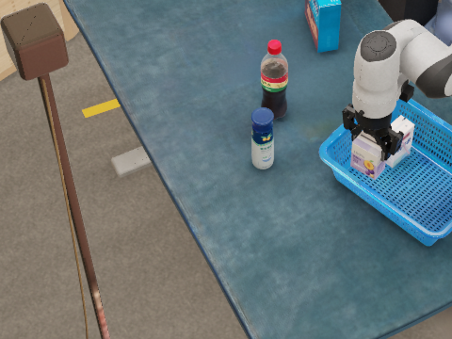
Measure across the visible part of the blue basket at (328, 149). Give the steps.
Actual span ≈ 25.0 cm
Edge pixels: (377, 209), (443, 120)
Apparent span = √((443 - 377)² + (209 - 120)²) = 111 px
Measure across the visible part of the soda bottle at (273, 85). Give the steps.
Actual span ≈ 6.0 cm
Edge pixels: (261, 85), (287, 85)
Apparent span = 287 - 261 = 26 px
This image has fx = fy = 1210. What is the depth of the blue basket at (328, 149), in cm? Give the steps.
Depth = focal length · actual span / apparent span = 1210 · 25.0 / 111 = 272.5 cm
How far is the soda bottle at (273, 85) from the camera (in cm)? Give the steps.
Depth = focal length · actual span / apparent span = 1210 · 6.0 / 26 = 279.2 cm
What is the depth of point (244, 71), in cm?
296.4
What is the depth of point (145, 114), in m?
2.90
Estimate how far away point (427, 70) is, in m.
2.31
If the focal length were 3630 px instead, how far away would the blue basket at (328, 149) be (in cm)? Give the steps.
Depth = focal length · actual span / apparent span = 3630 · 25.0 / 111 = 817.6 cm
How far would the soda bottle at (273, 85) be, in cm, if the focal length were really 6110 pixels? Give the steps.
Depth = focal length · actual span / apparent span = 6110 · 6.0 / 26 = 1410.0 cm
